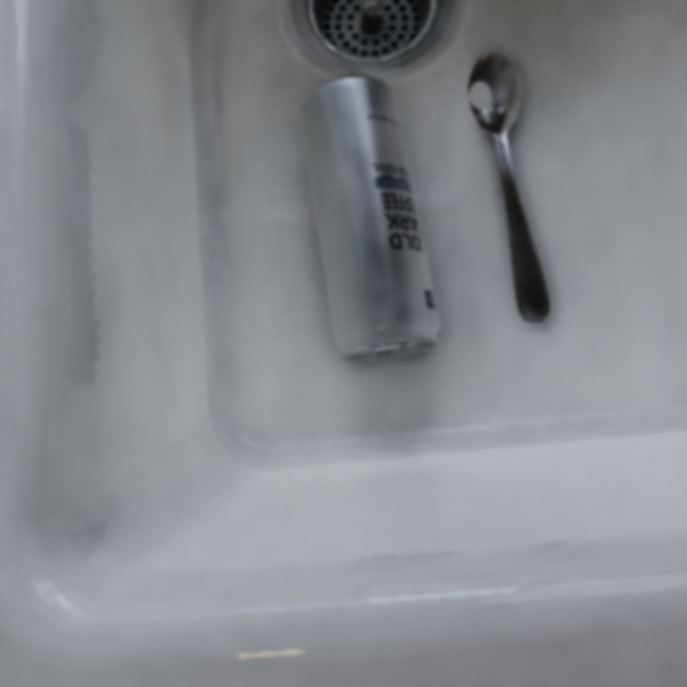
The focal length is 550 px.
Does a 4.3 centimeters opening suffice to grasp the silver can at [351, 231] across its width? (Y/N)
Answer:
N
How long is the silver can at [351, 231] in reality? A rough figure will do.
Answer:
approx. 16 centimeters
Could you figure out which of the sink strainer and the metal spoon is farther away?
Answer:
the sink strainer
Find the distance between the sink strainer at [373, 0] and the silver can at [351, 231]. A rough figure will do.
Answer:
approx. 19 centimeters
